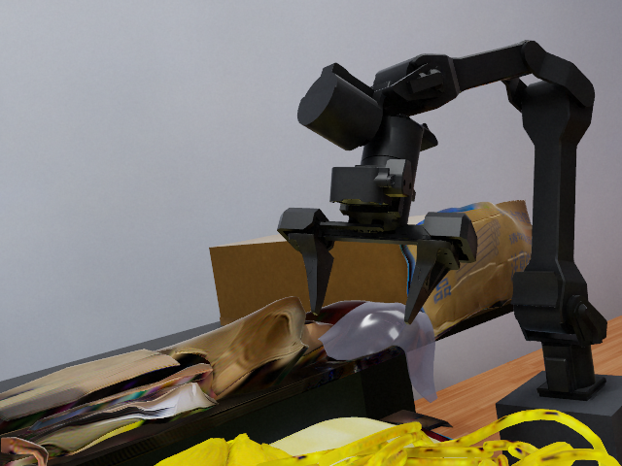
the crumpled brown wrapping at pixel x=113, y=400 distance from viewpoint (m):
0.77
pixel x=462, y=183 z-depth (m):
2.28
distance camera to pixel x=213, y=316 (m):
1.76
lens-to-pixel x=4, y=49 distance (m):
1.51
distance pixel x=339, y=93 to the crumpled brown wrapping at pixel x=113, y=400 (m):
0.44
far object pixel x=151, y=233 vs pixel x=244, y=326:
pixel x=151, y=233
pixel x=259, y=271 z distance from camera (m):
1.29
